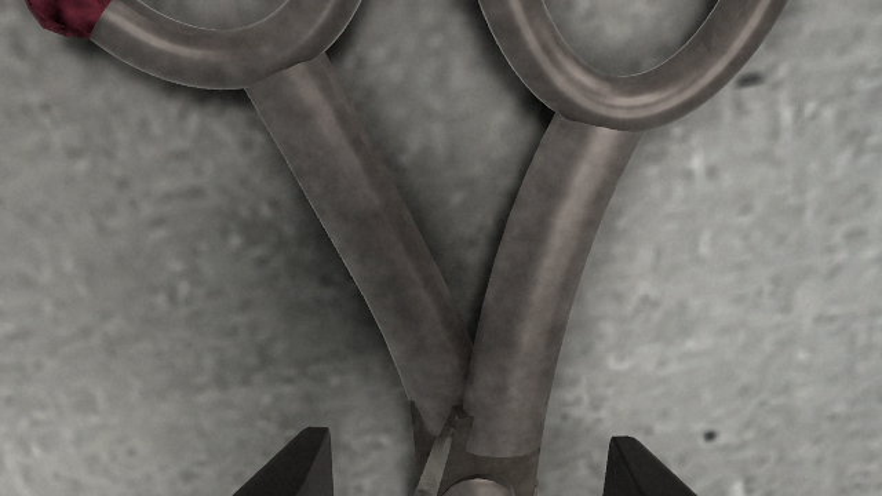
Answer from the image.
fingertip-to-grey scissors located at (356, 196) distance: 1.5 in
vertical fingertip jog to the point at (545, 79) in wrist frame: up by 1.9 in
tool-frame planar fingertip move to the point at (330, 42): left by 0.6 in / up by 2.0 in
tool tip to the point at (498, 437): 0.4 in
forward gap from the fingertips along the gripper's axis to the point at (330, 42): 0.4 in
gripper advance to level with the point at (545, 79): 0.4 in
